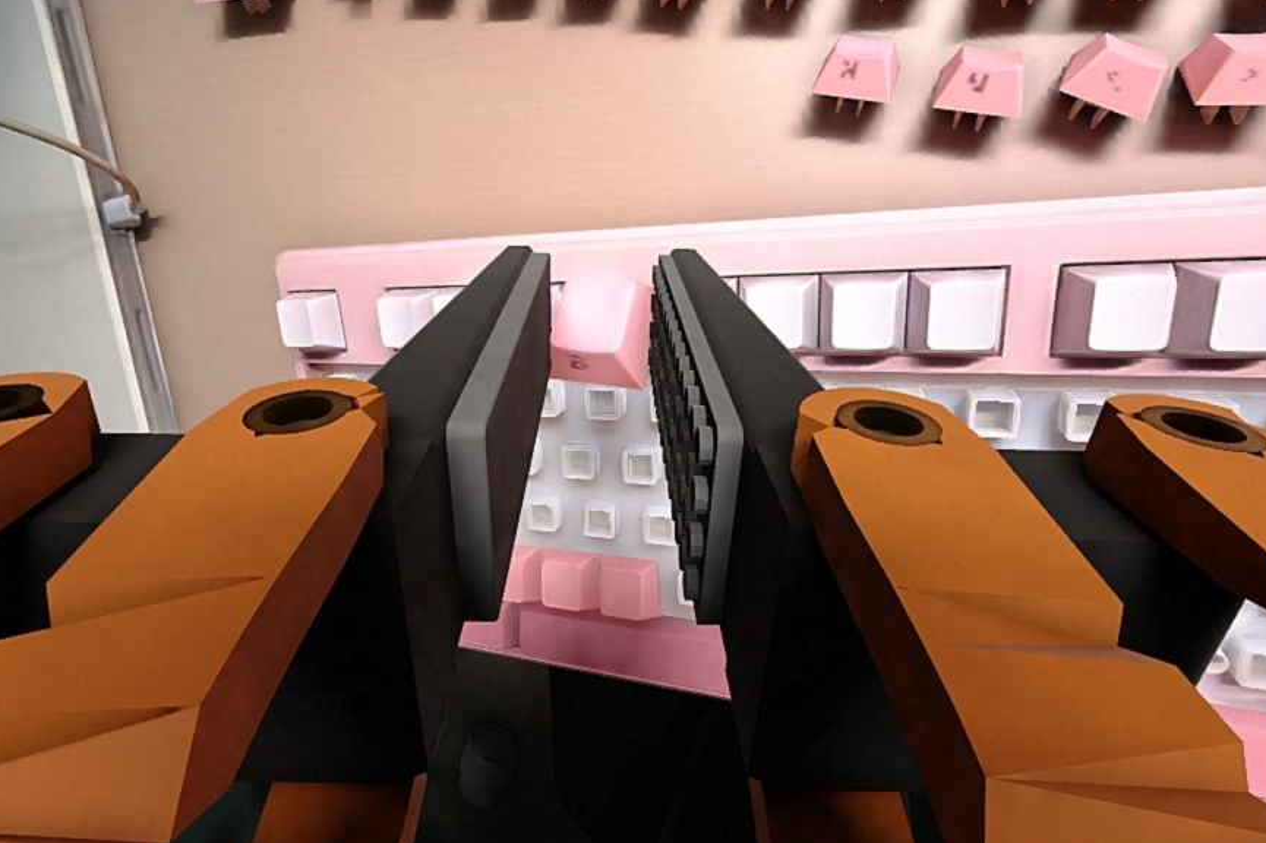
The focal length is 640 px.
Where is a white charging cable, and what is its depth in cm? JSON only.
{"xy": [122, 208], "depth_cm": 25.0}
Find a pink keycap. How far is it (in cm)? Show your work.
Position in the image: (1244, 57)
Edges: (1244, 35), (1247, 111)
Span in pixels = √((1247 - 1244)² + (111 - 35)²) = 76 px
Physical span ≈ 1.5 cm
Distance from the camera = focal length × physical span / span in pixels = 640 × 1.5 / 76 = 12.6 cm
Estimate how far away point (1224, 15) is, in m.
0.138
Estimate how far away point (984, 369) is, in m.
0.142
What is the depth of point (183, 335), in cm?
26.7
